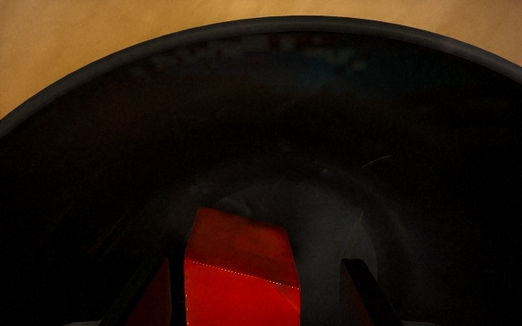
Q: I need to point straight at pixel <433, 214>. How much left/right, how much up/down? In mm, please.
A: Right 64 millimetres and up 19 millimetres
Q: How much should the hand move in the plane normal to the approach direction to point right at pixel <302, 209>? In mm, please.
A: Right 18 millimetres and up 19 millimetres
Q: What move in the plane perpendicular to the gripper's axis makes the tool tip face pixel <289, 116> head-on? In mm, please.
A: Right 11 millimetres and up 55 millimetres
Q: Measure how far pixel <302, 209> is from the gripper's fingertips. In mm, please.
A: ~31 millimetres
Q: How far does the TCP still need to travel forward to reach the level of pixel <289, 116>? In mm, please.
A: ~5 millimetres
